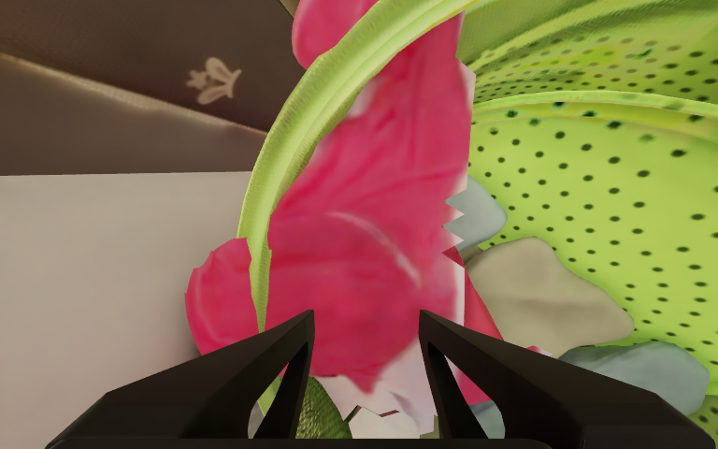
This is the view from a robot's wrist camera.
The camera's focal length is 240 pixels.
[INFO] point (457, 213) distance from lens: 15.5 centimeters
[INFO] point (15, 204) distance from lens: 14.2 centimeters
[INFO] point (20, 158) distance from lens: 25.8 centimeters
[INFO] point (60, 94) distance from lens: 24.4 centimeters
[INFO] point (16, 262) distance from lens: 12.9 centimeters
